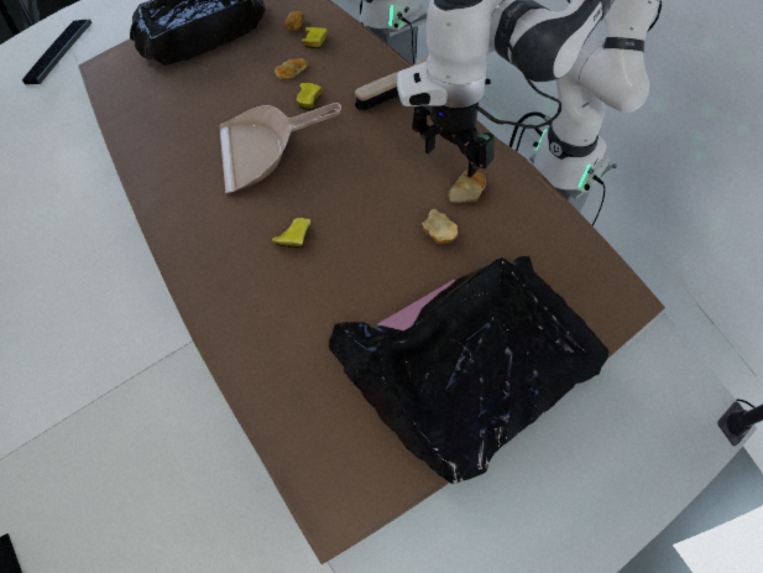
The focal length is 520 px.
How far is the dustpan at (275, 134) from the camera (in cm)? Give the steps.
Actual span ≈ 29.7 cm
Opposite edges: (222, 161), (338, 103)
Span in the image = √((338 − 222)² + (161 − 103)²) = 130 px
Depth = focal length × actual span ÷ span in the image = 520 × 29.7 ÷ 130 = 118.8 cm
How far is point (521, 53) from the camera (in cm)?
62.3
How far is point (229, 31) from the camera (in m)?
1.349
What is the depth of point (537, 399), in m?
0.750
